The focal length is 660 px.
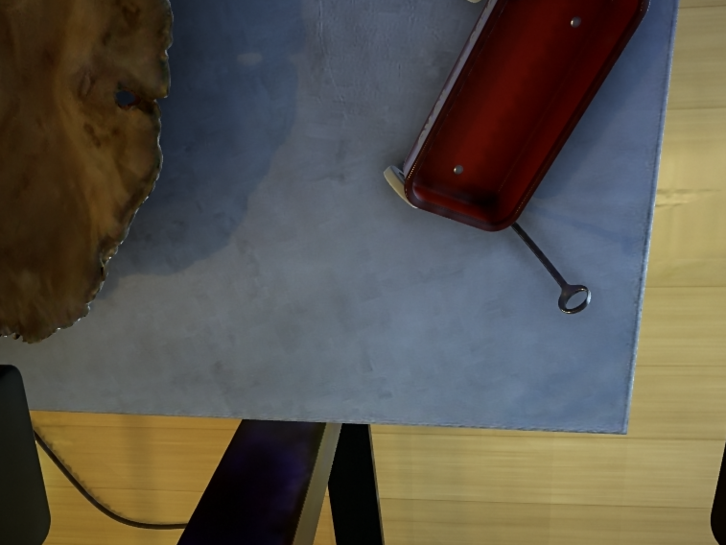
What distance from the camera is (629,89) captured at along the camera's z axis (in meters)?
0.263

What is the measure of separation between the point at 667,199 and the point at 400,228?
2.800ft

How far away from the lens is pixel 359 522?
1109 millimetres

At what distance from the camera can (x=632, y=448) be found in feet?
3.757

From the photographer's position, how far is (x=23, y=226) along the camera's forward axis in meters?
0.276

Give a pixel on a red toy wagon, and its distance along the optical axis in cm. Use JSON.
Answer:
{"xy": [491, 168], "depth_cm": 25.9}

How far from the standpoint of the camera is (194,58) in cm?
27.7

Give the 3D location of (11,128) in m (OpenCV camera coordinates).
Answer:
(-0.147, -0.060, 0.274)

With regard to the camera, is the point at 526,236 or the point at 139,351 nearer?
the point at 526,236

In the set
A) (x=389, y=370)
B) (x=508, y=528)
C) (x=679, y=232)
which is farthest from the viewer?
(x=508, y=528)

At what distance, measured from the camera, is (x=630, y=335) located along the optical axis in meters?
0.295

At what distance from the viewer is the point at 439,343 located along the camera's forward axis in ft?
1.002

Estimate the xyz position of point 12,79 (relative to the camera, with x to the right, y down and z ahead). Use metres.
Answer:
(-0.143, -0.079, 0.268)

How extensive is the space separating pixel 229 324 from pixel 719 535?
0.861ft

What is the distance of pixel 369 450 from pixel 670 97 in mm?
707

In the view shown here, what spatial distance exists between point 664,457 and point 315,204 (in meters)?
1.071

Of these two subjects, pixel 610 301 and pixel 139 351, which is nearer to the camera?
pixel 610 301

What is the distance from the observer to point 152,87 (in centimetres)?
23.1
